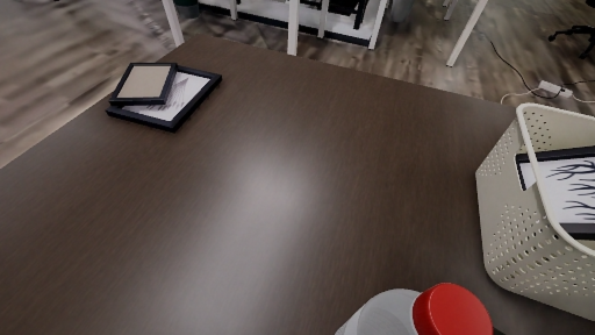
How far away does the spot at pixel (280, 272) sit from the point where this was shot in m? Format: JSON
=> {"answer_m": 0.360}
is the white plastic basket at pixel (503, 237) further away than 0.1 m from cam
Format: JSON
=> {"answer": true}
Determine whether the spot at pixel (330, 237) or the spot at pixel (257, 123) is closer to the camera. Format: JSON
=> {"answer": "spot at pixel (330, 237)"}
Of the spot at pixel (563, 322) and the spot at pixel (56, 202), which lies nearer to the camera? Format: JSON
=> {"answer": "spot at pixel (563, 322)"}
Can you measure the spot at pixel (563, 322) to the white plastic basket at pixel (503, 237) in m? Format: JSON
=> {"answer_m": 0.131}
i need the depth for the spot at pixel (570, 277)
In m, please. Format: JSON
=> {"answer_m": 0.287}
